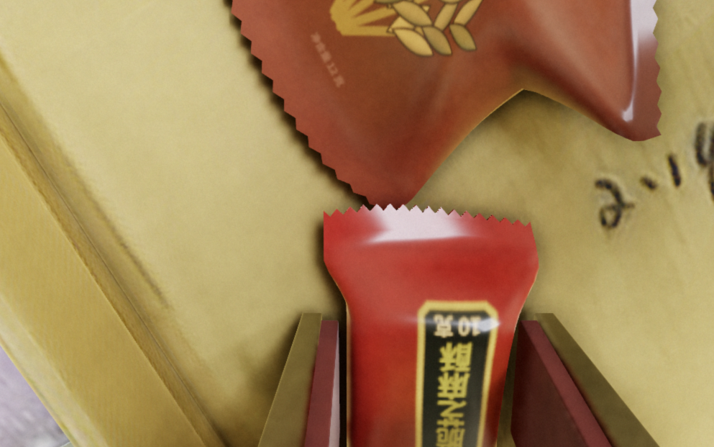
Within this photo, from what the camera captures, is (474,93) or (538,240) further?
(538,240)

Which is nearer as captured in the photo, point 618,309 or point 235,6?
point 235,6

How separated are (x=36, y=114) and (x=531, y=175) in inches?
3.40

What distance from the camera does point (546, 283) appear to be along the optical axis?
0.124 metres

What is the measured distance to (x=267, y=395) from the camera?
12.6 cm

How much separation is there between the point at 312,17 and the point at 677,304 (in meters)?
0.087

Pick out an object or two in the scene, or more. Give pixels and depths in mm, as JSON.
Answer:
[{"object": "red candy bar", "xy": [413, 282], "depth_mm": 105}]

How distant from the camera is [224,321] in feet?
0.400

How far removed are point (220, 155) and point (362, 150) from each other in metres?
0.026

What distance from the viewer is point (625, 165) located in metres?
0.119

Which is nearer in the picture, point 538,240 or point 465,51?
point 465,51

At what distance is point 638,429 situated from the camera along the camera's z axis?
3.28 inches

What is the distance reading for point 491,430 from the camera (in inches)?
4.28

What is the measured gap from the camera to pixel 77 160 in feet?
0.372

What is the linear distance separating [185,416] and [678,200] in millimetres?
97

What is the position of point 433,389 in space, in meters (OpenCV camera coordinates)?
(0.012, 0.027, 0.106)

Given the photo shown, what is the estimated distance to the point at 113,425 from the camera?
3.68 inches

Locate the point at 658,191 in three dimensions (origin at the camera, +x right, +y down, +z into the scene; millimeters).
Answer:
(55, -6, 121)
